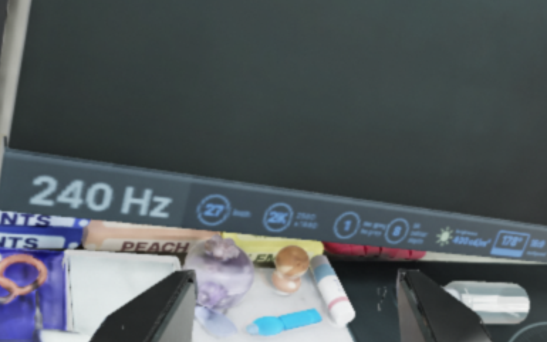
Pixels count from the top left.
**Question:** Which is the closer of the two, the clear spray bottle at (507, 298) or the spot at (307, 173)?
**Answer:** The spot at (307, 173)

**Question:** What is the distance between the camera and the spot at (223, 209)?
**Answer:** 223 millimetres

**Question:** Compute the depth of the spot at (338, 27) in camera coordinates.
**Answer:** 219 millimetres

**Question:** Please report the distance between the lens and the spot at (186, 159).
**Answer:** 213 millimetres

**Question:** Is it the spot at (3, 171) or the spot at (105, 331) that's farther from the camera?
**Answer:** The spot at (3, 171)

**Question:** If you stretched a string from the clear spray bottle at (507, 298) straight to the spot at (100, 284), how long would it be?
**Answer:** 305 millimetres

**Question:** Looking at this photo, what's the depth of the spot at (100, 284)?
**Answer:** 353 millimetres

